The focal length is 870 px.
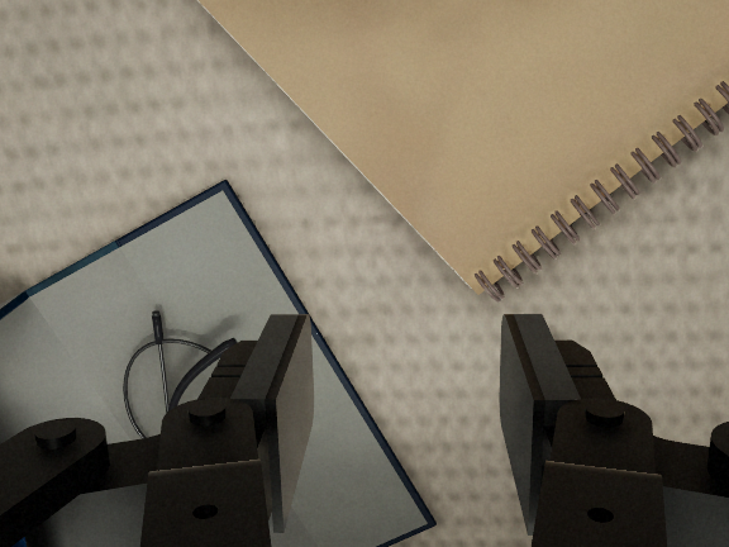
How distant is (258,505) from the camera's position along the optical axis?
8.7cm

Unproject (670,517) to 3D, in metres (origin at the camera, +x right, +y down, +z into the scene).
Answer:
(0.038, 0.030, 0.107)

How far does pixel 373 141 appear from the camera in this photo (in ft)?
0.933

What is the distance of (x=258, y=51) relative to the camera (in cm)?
27.7

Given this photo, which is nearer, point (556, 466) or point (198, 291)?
point (556, 466)

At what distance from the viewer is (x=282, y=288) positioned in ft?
1.025

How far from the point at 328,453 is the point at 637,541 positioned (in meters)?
0.261

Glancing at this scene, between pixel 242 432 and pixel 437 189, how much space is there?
0.617 feet

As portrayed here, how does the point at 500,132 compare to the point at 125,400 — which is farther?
the point at 125,400

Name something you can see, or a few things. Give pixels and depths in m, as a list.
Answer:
- glasses (158, 337): 0.315 m

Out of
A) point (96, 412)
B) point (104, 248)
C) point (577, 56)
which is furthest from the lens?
point (96, 412)

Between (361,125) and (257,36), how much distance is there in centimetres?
4.3

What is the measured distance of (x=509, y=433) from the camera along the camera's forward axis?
0.483ft

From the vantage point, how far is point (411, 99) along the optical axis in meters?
0.279

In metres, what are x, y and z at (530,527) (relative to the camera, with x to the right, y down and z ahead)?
(0.024, 0.037, 0.127)

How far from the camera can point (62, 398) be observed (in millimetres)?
331

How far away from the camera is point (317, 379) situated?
32.3 cm

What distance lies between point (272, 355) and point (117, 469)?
1.28 inches
